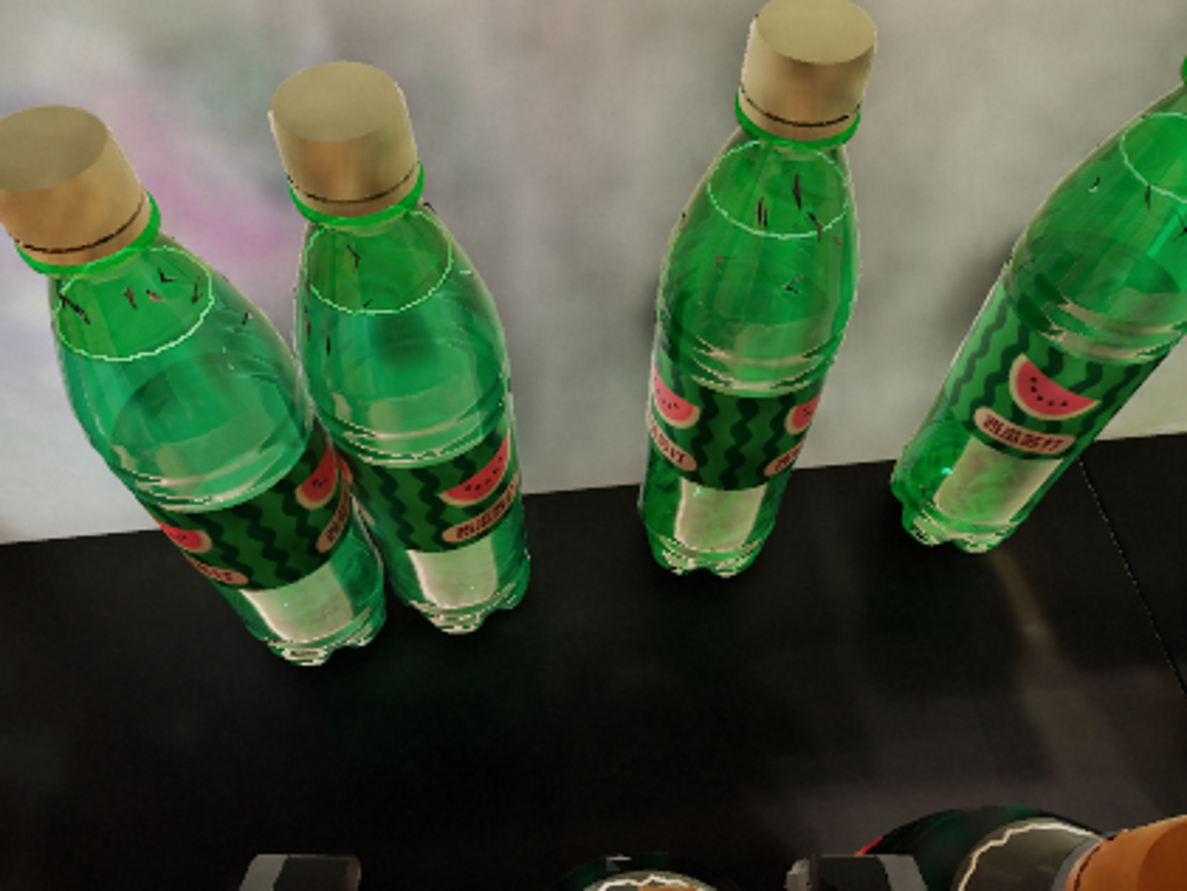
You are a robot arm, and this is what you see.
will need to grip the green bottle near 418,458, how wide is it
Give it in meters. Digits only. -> 0.059
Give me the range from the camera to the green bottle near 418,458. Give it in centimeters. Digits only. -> 26.2
